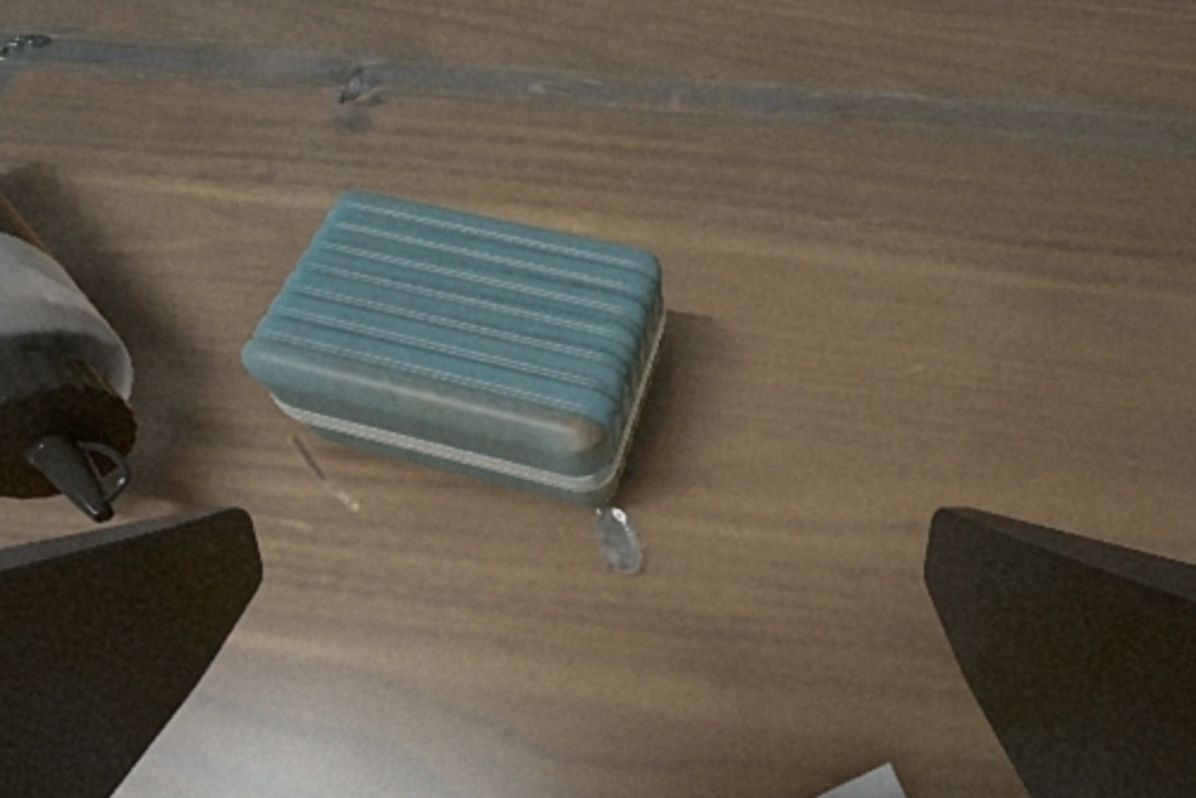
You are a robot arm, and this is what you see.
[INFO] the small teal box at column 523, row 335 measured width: 11 centimeters.
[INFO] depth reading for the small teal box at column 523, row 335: 18 centimeters.
